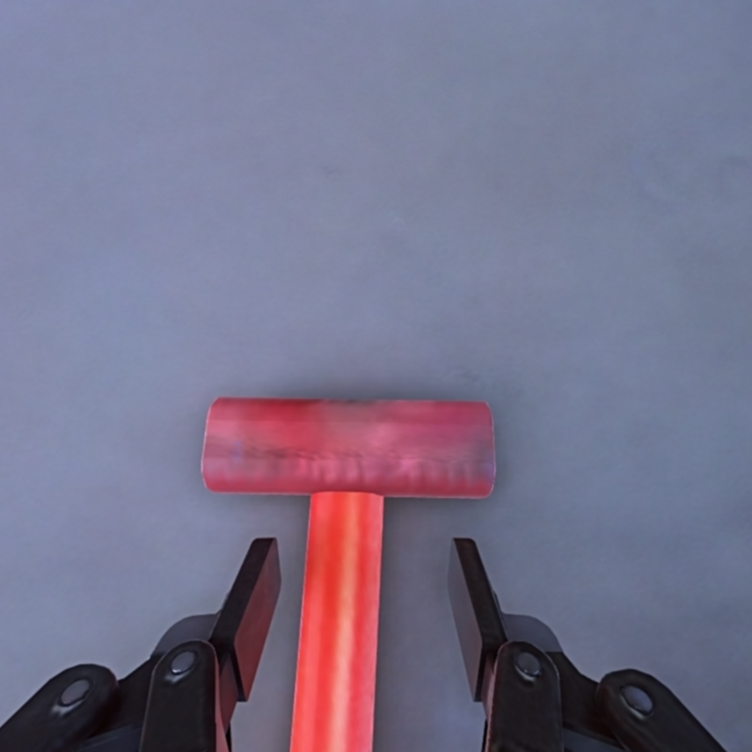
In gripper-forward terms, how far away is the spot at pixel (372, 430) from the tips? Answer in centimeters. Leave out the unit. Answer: 1.4
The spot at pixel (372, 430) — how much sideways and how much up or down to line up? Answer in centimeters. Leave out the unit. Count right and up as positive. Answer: (0.3, 3.9)
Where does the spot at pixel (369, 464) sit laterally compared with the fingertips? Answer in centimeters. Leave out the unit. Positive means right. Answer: 0.2
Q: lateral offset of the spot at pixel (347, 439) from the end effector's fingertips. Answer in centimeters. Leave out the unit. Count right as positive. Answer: -0.6
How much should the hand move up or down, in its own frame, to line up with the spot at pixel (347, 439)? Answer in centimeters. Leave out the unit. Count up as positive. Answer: 3.6
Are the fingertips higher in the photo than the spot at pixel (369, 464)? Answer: no
